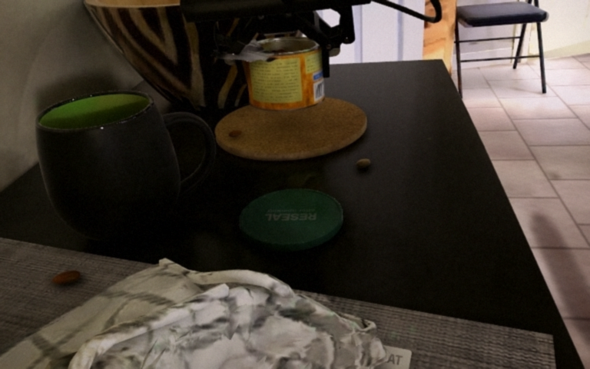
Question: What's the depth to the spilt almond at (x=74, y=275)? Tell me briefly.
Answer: Looks like 37.5 cm.

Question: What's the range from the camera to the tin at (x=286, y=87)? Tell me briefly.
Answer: The depth is 51.8 cm.

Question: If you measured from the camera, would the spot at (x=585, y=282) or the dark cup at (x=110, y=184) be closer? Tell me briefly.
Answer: That's the dark cup at (x=110, y=184).

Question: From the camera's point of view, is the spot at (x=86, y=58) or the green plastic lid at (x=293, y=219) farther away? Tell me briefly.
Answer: The spot at (x=86, y=58) is farther.

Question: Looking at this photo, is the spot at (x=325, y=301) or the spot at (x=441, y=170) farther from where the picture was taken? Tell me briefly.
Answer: The spot at (x=441, y=170) lies farther out.

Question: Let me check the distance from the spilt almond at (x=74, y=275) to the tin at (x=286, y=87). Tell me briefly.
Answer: About 26.8 cm, straight-line.

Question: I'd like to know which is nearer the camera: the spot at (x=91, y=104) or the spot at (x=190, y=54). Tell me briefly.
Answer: The spot at (x=91, y=104).

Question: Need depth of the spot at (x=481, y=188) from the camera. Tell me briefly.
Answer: I'd say 45.1 cm.

